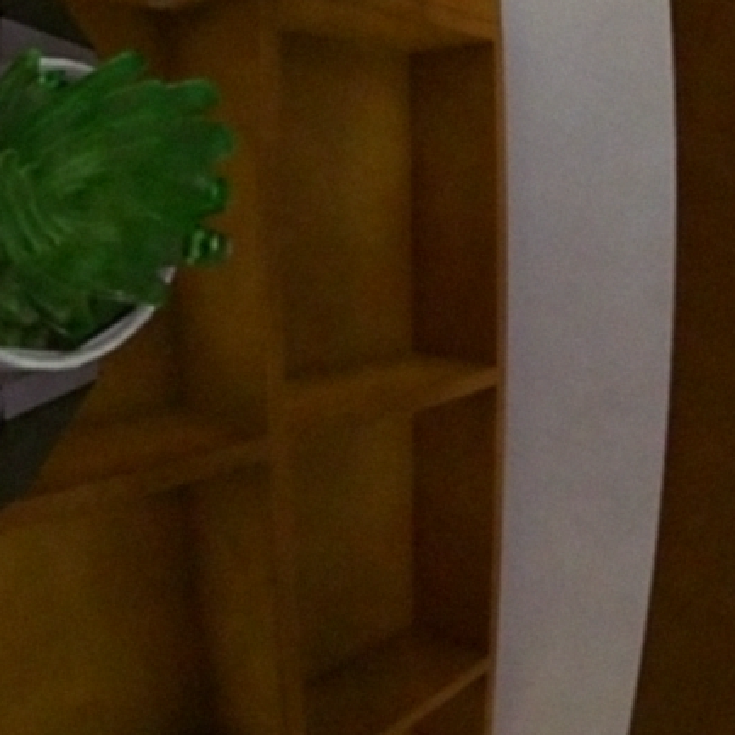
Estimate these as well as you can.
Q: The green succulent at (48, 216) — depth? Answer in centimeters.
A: 11.2 centimeters
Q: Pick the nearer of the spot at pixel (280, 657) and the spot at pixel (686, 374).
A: the spot at pixel (686, 374)
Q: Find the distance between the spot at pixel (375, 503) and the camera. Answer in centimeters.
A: 32.0 centimeters
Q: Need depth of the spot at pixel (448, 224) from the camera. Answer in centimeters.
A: 29.9 centimeters
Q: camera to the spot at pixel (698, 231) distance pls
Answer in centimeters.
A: 7.1 centimeters
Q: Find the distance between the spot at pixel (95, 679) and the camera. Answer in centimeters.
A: 23.1 centimeters
